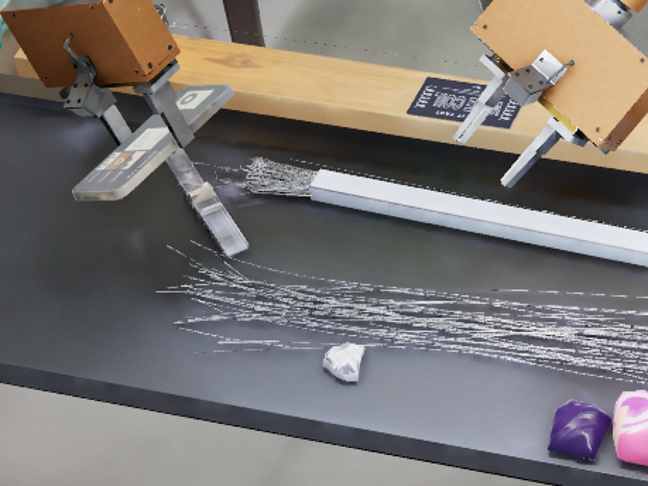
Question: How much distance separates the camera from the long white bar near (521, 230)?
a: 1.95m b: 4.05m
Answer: b: 4.05m

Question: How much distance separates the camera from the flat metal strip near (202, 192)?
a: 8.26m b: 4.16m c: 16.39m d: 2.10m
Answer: b: 4.16m

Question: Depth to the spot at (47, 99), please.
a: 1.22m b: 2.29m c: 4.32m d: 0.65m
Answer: c: 4.32m

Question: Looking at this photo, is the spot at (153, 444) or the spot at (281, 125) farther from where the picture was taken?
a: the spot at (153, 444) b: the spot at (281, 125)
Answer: a: the spot at (153, 444)

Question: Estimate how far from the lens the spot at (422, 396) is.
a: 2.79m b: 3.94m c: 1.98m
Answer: b: 3.94m

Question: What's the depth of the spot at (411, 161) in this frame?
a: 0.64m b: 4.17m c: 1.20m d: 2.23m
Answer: b: 4.17m

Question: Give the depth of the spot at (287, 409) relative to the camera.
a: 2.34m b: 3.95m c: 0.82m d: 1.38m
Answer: b: 3.95m

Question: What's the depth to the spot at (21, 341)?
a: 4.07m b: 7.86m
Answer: a: 4.07m

